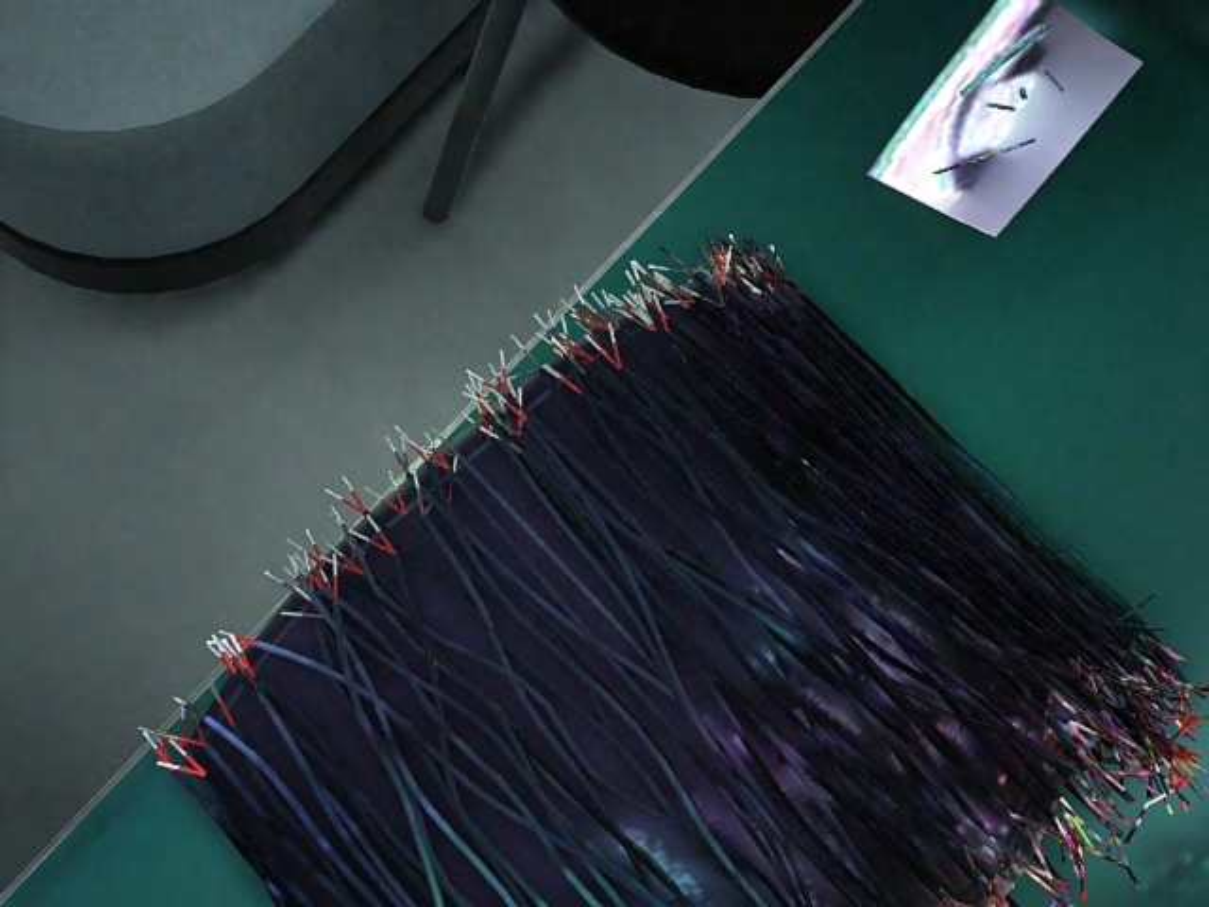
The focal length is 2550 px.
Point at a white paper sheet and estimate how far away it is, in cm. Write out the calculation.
Position in the image: (990, 197)
Opposite edges: (942, 70), (1061, 162)
Apparent size = √((1061 - 942)² + (162 - 70)²) = 150 px
Actual size ≈ 6.4 cm
Depth = focal length · actual size / apparent size = 2550 · 6.4 / 150 = 108.8 cm
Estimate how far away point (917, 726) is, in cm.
90.0
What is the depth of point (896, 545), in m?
0.937
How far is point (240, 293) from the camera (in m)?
1.855
